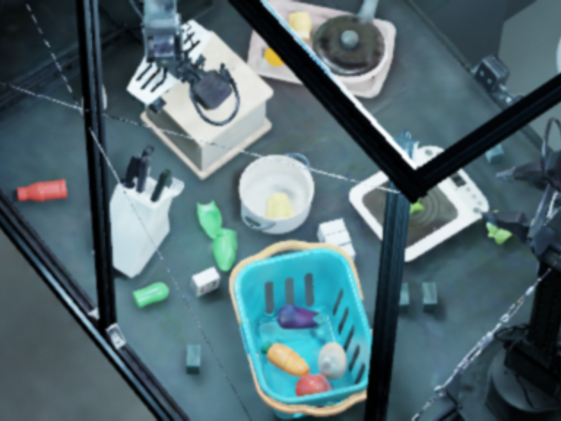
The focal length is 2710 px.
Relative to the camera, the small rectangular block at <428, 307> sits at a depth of four hundred ten centimetres.
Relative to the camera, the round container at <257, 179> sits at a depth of four hundred twenty-two centimetres.
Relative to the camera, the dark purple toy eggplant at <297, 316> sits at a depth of four hundred seven centimetres.
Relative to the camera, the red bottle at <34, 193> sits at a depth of four hundred eighteen centimetres.
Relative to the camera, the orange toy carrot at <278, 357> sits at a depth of four hundred three centimetres.
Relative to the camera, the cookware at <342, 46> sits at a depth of four hundred twenty-nine centimetres.
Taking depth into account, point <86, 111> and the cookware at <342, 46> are eighty-six centimetres apart.
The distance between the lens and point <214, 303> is four hundred twelve centimetres.
